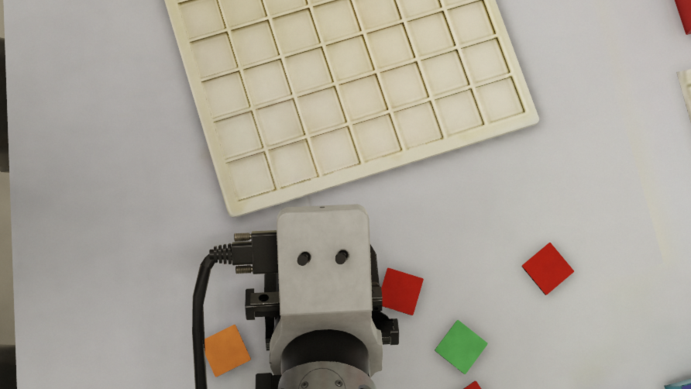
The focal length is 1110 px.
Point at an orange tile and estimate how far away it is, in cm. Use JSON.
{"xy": [231, 349], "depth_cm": 70.5}
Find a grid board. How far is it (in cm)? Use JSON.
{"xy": [273, 85], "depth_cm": 74.8}
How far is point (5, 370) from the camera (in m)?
0.771
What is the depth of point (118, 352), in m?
0.704
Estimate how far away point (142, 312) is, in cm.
71.1
